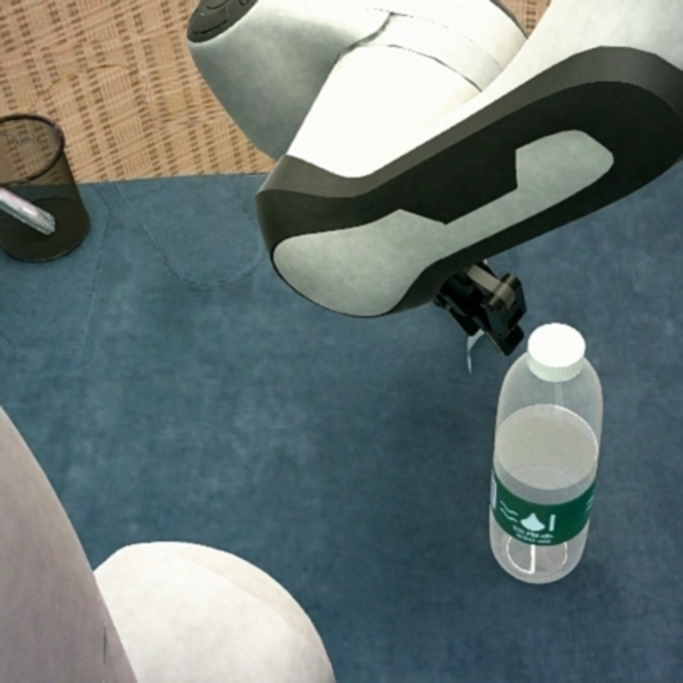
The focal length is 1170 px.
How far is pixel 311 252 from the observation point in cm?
54.5

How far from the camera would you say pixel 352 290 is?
0.554 m

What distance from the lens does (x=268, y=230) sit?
1.838 ft

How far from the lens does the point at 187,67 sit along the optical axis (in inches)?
63.89

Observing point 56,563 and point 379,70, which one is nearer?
point 56,563

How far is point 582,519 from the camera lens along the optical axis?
733 millimetres

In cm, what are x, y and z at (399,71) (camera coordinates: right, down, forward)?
(2.8, -12.8, 55.6)

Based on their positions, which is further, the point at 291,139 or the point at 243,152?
the point at 243,152

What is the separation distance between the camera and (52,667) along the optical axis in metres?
0.176

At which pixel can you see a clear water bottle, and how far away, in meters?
(540,548), 0.747 meters

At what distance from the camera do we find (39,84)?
150.1cm

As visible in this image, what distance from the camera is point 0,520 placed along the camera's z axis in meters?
0.160

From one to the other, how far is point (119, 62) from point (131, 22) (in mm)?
58

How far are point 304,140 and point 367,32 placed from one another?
64 mm

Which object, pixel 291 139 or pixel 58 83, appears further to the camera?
pixel 58 83

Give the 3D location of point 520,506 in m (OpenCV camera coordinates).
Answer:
(0.109, 0.100, 0.713)

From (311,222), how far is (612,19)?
0.181m

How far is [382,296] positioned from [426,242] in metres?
0.053
